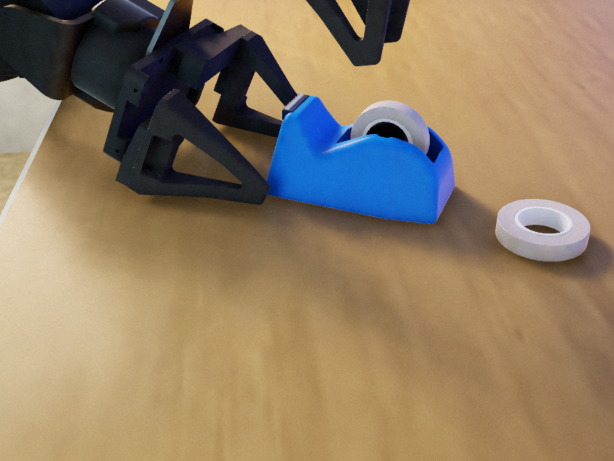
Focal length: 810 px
From the blue tape dispenser at (364, 178), how far is the white tape roll at (516, 243) in mm? Just the number.
91

i need the depth for the white tape roll at (516, 243)
(Unit: mm) Just the number.
428

Depth reading at the blue tape dispenser at (364, 178) in mm? Just the number.
460

From the camera, how far is the surface at (572, 238) in mm? Just the number.
426

How far into the scene is the surface at (355, 137), counting from the camera in mm? Just the number.
472

In this photo, does the surface at (118, 18) lie less than 300 mm from the point the shot was taken from?
nope

What's the as-the-crow-flies distance from the surface at (118, 18) to the surface at (355, 137) in mm? Just the number.
161

Judging from the image, how far is the surface at (173, 60) from the surface at (368, 109) in mm? Just the number.
126

